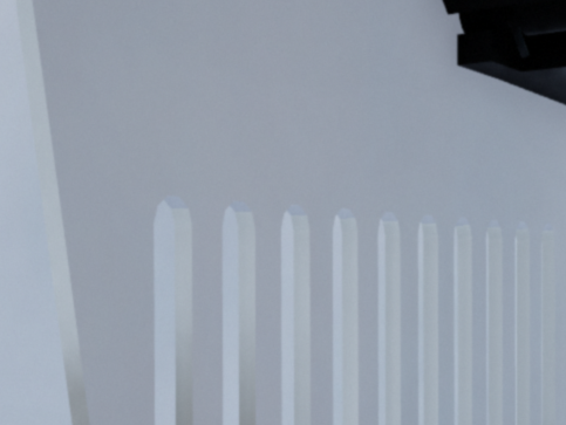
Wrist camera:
Query: Let me know whether the white slotted panel at x=149, y=77 is farther from the camera than 0.072 m.
Result: yes
Query: quick q: the point at x=478, y=293 under 0.3 m from the cam?
Result: yes
Query: need distance the point at x=517, y=197 to the white slotted panel at x=149, y=77
Result: 0.099 m
Query: The point at x=500, y=4 and the point at x=253, y=145: which of them is farther from the lens?
Result: the point at x=500, y=4
Query: What's the camera depth reading for the point at x=222, y=170?
Result: 0.132 m
Query: Tell me how far into the scene the point at x=148, y=200 sits, measured from the camera.
Result: 0.121 m
